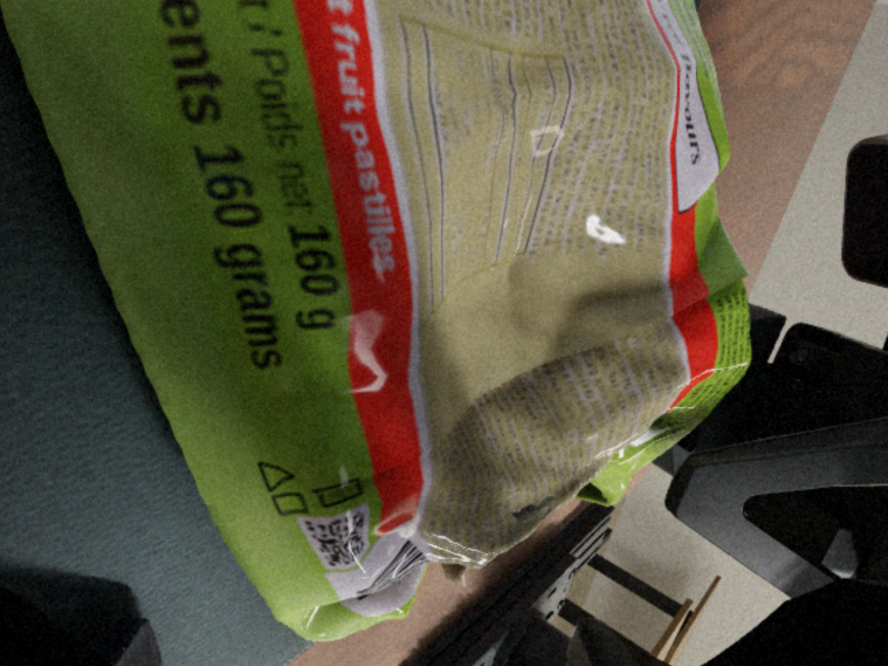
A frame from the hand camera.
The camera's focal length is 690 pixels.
Tell me whether the spot at (474, 143) or the spot at (476, 424) is closer to the end effector's fingertips. Answer: spot at (476, 424)
